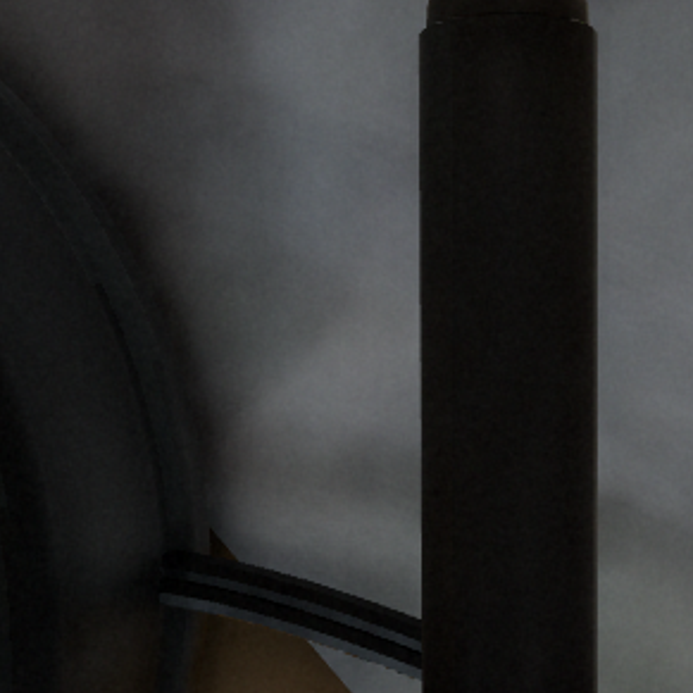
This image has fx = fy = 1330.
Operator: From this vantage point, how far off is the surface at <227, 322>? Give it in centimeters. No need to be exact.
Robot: About 18 centimeters from the camera.
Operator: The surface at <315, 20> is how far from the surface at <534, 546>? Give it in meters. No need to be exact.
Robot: ~0.11 meters
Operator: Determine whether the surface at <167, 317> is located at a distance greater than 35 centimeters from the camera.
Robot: no
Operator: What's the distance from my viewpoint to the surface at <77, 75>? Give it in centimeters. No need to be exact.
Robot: Around 18 centimeters.
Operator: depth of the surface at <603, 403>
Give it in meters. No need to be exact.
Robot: Close to 0.17 meters.
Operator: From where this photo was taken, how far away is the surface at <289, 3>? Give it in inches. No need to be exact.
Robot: 7 inches.
